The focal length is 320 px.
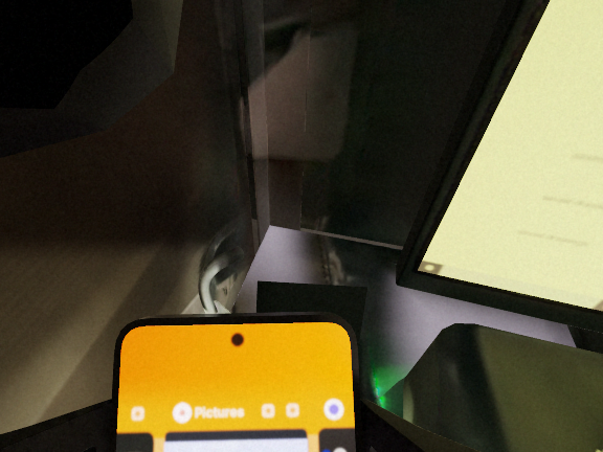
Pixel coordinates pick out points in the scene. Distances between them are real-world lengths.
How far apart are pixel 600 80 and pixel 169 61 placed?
15.6 centimetres

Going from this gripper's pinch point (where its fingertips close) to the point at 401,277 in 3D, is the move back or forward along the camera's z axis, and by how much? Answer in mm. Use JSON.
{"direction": "forward", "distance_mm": 99}

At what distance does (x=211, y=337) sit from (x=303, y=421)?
0.128 feet

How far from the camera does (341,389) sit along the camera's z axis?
4.07 inches

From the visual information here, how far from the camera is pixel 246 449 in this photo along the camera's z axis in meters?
0.10

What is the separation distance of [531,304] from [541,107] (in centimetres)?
12.1

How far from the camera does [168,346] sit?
101 millimetres

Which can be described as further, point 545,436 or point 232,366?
point 545,436

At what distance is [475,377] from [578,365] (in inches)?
2.14

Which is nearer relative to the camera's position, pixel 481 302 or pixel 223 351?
pixel 223 351

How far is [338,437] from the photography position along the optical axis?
10.1cm

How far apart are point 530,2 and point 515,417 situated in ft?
0.54

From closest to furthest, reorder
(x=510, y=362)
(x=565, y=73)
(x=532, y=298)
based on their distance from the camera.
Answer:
(x=565, y=73)
(x=510, y=362)
(x=532, y=298)

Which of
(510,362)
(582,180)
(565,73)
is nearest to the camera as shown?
(565,73)

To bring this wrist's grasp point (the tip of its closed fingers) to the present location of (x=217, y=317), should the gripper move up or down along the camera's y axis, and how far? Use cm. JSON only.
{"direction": "up", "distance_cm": 3.4}

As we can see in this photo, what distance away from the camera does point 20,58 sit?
20 millimetres

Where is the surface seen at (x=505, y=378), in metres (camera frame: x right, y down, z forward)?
(0.098, 0.074, 0.163)

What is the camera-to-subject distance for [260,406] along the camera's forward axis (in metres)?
0.10

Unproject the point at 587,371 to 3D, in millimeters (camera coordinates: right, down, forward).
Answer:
(140, 72, 169)

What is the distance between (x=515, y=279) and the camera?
18.5cm

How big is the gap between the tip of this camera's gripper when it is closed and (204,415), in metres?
0.01

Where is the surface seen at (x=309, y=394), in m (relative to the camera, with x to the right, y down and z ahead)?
(0.002, 0.054, 0.102)

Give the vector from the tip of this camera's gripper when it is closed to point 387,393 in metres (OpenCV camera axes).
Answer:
(0.083, 0.058, 0.132)

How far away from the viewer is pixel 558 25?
11.1 cm

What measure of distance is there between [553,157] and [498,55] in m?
0.05

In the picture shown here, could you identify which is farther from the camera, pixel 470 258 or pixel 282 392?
pixel 470 258

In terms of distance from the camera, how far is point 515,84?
124 millimetres
